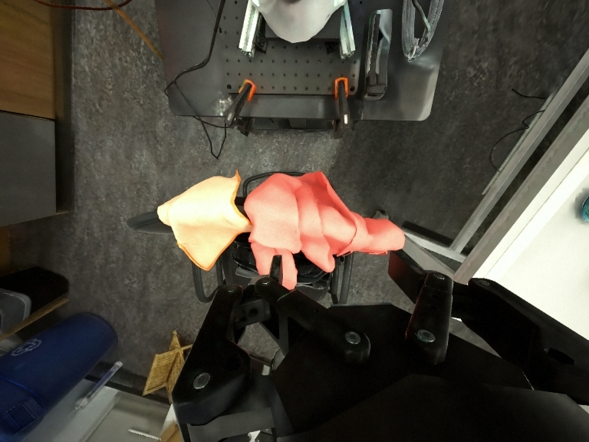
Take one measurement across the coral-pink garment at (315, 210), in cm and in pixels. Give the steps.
True size ≈ 25.4 cm
Edge pixels: (302, 175), (334, 261)
Size in pixels = sqrt((334 - 302)^2 + (261 - 175)^2) = 92 px
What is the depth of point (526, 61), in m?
1.003
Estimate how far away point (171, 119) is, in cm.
117.4
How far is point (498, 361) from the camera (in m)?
0.064
